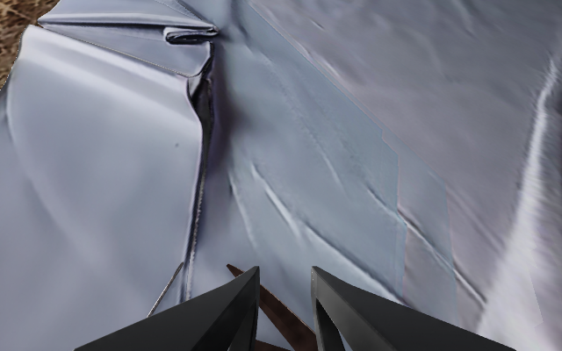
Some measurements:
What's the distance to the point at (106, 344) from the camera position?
I'd estimate 34 millimetres.

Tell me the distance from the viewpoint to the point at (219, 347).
About 45 millimetres.

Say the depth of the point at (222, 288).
Close to 65 millimetres.

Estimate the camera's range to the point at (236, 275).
Depth: 195 millimetres.

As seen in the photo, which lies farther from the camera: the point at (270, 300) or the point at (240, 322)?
The point at (270, 300) is further away.

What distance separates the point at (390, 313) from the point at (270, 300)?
roughly 163 millimetres

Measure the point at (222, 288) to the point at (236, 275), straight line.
Just about 143 millimetres.

